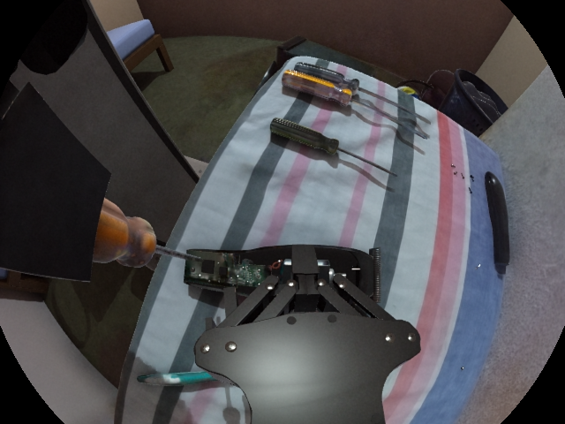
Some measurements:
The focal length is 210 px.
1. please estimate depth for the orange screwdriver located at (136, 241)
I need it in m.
About 0.044 meters
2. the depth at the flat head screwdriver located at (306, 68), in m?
About 0.208 meters
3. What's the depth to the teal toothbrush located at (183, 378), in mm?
About 116 millimeters
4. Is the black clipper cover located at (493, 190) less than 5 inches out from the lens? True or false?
False
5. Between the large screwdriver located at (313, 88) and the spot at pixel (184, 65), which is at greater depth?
The spot at pixel (184, 65)
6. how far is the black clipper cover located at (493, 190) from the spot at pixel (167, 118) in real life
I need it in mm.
About 1441 millimeters
